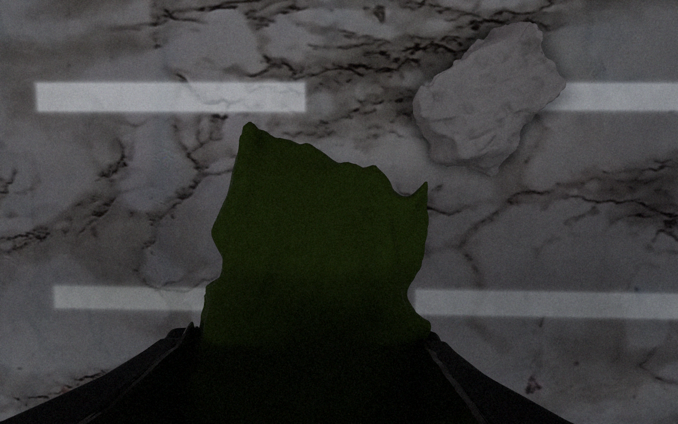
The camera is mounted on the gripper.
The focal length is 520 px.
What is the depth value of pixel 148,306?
24.8 centimeters.
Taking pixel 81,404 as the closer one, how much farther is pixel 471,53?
12.0 centimeters.
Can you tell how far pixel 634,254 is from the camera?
23.6 centimeters.
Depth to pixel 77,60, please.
23.6 centimeters.
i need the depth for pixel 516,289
24.0 centimeters.
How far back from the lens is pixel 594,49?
22.6 centimeters.
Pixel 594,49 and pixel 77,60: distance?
22.8 centimeters.
